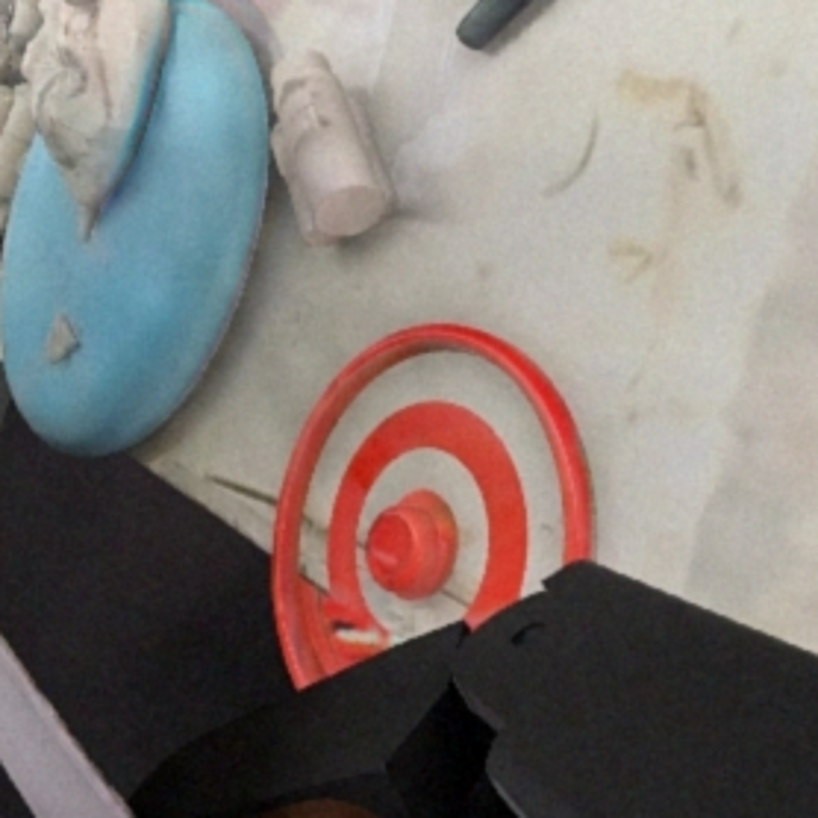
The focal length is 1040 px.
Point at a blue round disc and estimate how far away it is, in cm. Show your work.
Position in the image: (160, 245)
Endpoints: (58, 450), (207, 3)
Apparent size = √((207 − 58)² + (450 − 3)²) = 471 px
Physical size ≈ 17.2 cm
Depth = focal length × physical size ÷ apparent size = 1040 × 17.2 ÷ 471 = 38.0 cm
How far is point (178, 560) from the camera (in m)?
1.77
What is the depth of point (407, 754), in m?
0.06
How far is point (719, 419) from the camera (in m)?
0.21
